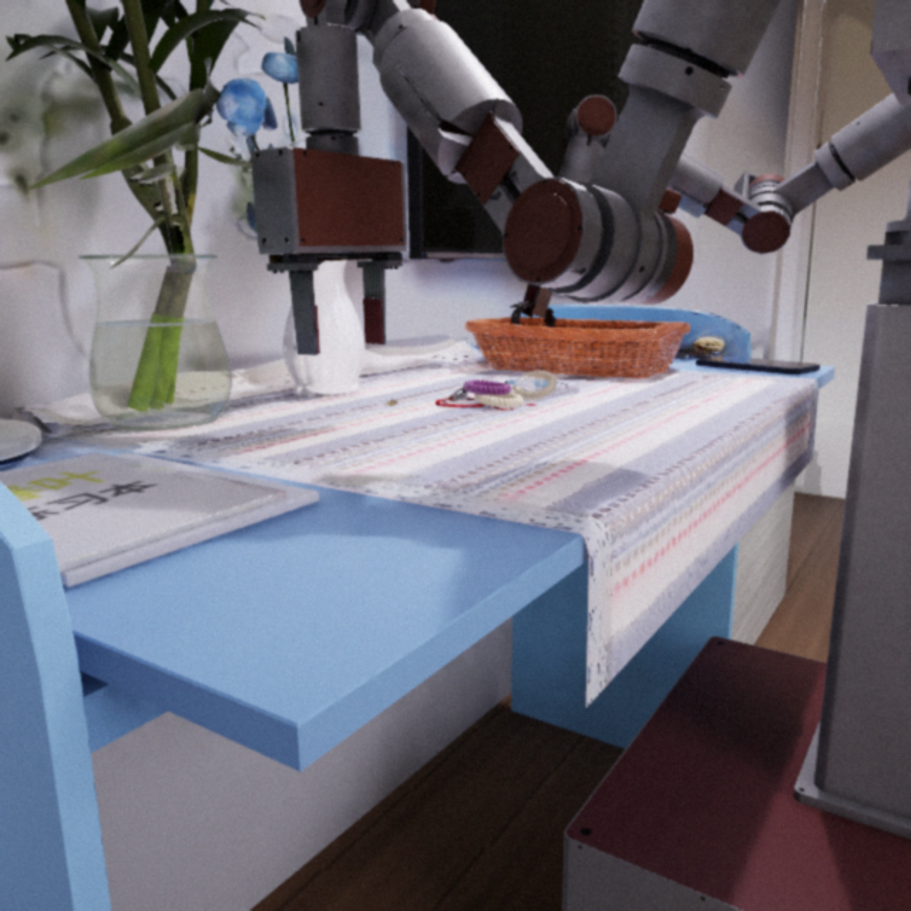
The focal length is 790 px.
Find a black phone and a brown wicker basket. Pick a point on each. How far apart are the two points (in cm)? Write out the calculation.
Black phone: pixel (748, 363), depth: about 113.7 cm
Brown wicker basket: pixel (659, 343), depth: about 106.3 cm
Difference in the image plane: about 14.7 cm
Depth difference = 113.7 - 106.3 = 7.4 cm
Straight-line distance = sqrt(difference in the image plane^2 + depth difference^2) = sqrt(14.7^2 + 7.4^2) = 16.5 cm
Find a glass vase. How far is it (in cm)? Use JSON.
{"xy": [185, 365], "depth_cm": 73.8}
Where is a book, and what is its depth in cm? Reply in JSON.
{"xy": [128, 497], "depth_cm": 49.5}
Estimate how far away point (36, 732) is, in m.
0.34
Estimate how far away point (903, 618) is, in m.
0.84
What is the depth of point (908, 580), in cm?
82.8
